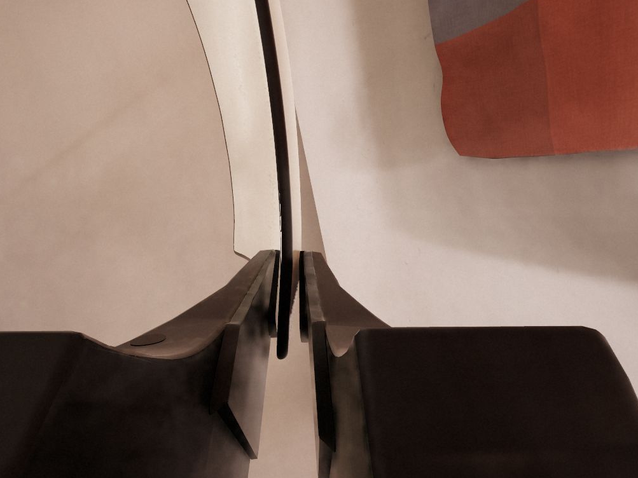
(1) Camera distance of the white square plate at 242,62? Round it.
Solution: The white square plate at 242,62 sits 0.22 m from the camera.
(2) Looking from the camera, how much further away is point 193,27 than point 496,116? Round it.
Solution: The extra depth of point 193,27 over point 496,116 is 0.31 m.
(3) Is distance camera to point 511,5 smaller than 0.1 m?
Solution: No
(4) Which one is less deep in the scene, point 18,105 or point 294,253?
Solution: Looking at point 18,105 and point 294,253, the camera sits closer to point 294,253.
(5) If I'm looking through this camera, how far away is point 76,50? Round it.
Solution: As far as I can tell, point 76,50 is 0.48 m from the camera.
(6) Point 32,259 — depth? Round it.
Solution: Measured from the camera, point 32,259 is 0.48 m away.
